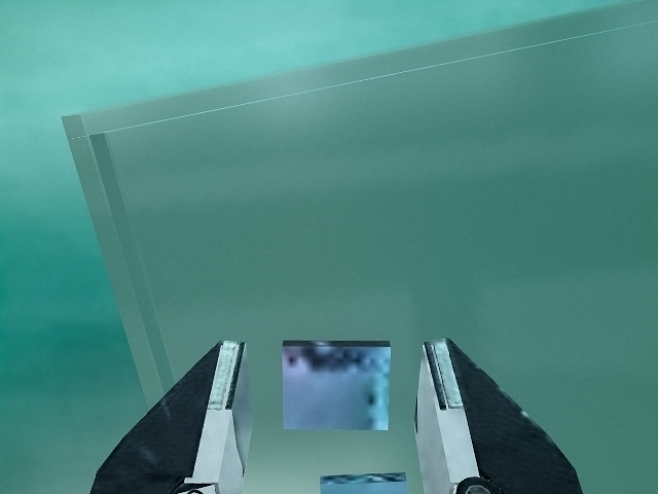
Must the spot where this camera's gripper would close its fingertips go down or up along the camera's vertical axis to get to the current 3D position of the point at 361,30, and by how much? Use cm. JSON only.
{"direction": "up", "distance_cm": 9.2}

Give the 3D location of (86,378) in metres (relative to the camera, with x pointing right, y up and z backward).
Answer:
(-0.077, -0.042, -0.186)

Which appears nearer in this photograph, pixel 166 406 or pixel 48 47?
pixel 166 406

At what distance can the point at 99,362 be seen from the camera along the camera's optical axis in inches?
7.28

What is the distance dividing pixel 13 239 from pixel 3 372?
0.146ft

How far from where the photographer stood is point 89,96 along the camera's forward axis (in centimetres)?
16.5

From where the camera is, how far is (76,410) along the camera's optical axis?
7.44 inches

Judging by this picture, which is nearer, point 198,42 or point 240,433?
point 240,433

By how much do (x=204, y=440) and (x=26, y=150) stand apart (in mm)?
108

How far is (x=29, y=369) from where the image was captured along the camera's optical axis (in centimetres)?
18.6

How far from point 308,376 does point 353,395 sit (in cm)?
1.5

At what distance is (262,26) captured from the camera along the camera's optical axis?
0.160 meters

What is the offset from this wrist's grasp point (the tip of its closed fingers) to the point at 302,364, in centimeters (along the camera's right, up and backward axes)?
(-0.9, -0.2, -3.4)

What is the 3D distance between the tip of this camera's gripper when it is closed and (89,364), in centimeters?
8.8

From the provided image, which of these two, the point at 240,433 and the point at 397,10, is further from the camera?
the point at 397,10

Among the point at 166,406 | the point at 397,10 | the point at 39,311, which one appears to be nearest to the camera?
the point at 166,406

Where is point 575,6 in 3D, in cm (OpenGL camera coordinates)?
(6.7, 6.5, -15.8)

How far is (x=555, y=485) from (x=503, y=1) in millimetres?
121

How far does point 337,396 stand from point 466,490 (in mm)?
80

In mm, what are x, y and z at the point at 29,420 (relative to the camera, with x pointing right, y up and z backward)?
(-98, -56, -190)

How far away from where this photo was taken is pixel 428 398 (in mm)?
126

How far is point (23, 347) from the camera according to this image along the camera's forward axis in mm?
184

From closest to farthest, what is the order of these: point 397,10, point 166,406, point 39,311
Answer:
point 166,406 → point 397,10 → point 39,311

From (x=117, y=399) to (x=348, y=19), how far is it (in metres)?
0.136

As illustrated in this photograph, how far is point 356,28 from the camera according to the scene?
0.524 feet

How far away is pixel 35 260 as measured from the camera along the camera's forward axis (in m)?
0.177

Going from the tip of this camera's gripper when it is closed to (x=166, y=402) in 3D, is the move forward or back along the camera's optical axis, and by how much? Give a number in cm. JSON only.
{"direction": "back", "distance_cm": 2.3}
